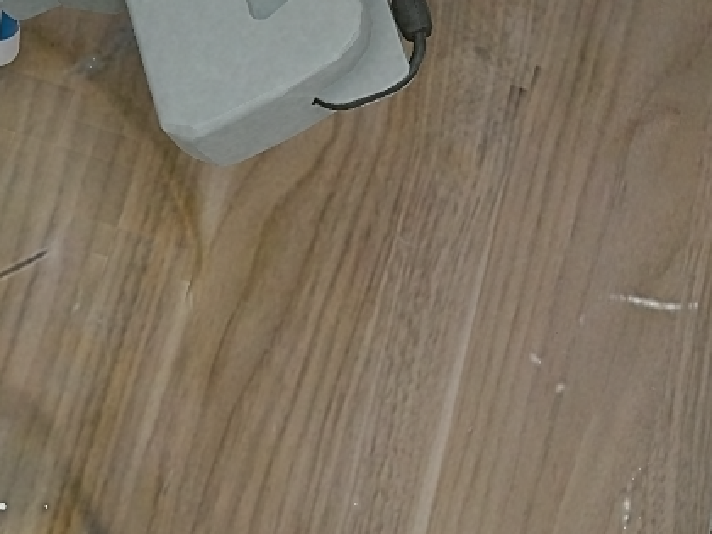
Query: Find the distance between point <26, 289> and the camera. Use metres.
Result: 0.618 meters
Query: What's the distance to point <412, 165> from the camera position? Use metres.
Result: 0.675 meters
Query: Let me know the depth of point <463, 9>. Use metres.
Result: 0.710 meters
Query: If I drew a straight line from point <26, 289> to point <161, 248>, how long would it be? Use metres.
Result: 0.054 meters
Query: Looking at this photo, what's the depth of point <161, 248>? Use metres.
Result: 0.636 meters
Query: Is the camera more than 0.9 meters away from point <26, 309>?
Result: Nope
Query: I need the actual distance from point <412, 165> to point <31, 292>, not the on-screen one. Use metres.
Result: 0.161 meters
Query: Determine the distance from point <26, 309> to point <514, 360>. Use metres.
Result: 0.187 meters
